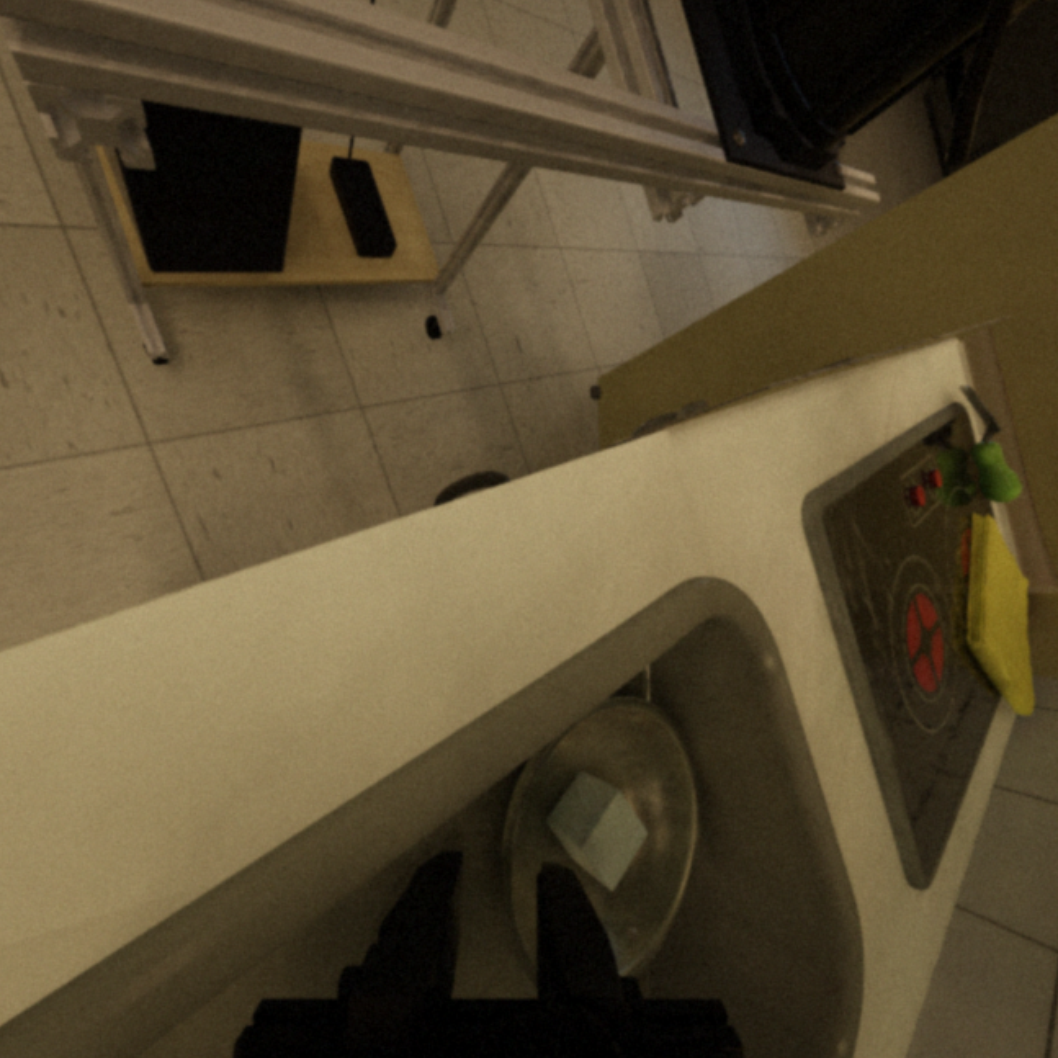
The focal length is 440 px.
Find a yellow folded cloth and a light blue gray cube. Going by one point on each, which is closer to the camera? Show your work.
Yellow folded cloth: pixel (1008, 635), depth ≈ 29.4 cm
Light blue gray cube: pixel (584, 816), depth ≈ 16.6 cm
Compare the depths: 16.6 < 29.4
Answer: light blue gray cube
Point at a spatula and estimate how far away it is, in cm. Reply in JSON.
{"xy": [995, 471], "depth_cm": 30.6}
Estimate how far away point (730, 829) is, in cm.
18.5
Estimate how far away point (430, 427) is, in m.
0.841
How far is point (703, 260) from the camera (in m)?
1.416
